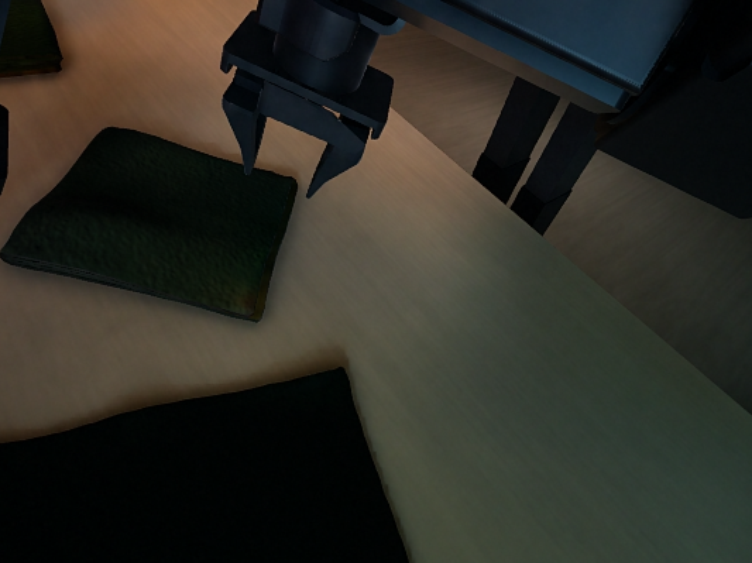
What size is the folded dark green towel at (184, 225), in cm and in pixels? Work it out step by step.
Actual size ≈ 16.8 cm
Edges: (50, 191), (279, 249)
Size in the image = √((279 − 50)² + (249 − 191)²) = 236 px
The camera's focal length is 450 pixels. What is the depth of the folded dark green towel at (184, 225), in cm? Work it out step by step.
Distance = focal length × actual size ÷ size in the image = 450 × 16.8 ÷ 236 = 32.0 cm
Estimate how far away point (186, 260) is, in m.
0.320
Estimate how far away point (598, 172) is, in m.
1.969
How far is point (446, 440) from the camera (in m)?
0.292
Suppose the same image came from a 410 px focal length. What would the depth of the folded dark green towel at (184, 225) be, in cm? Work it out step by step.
Distance = focal length × actual size ÷ size in the image = 410 × 16.8 ÷ 236 = 29.2 cm
